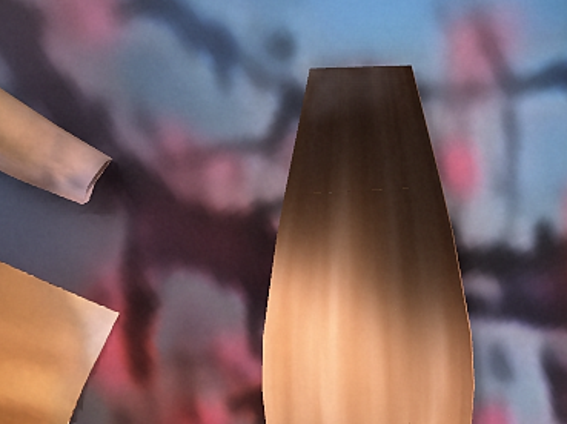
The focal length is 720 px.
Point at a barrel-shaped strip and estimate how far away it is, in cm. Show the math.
Position in the image: (354, 355)
Opposite edges: (265, 315), (468, 315)
Span in the image = 468 − 265 = 203 px
Actual span ≈ 3.1 cm
Depth = focal length × actual span / span in the image = 720 × 3.1 / 203 = 11.0 cm
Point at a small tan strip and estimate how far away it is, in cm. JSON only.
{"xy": [11, 145], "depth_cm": 10.5}
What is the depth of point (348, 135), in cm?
10.6
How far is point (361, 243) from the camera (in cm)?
10.8
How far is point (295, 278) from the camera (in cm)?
11.0
